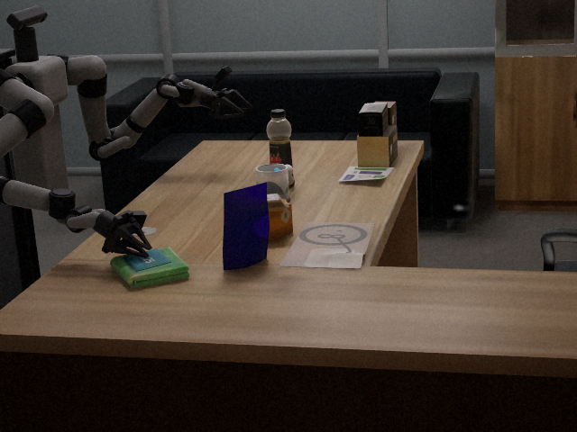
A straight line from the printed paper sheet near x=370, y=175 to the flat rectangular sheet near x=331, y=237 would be 2 ft long.
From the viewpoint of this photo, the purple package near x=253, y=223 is 8 ft away.
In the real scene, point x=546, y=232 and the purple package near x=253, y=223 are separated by 3 ft, point to point.
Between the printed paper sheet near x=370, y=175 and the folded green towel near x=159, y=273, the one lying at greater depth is the printed paper sheet.
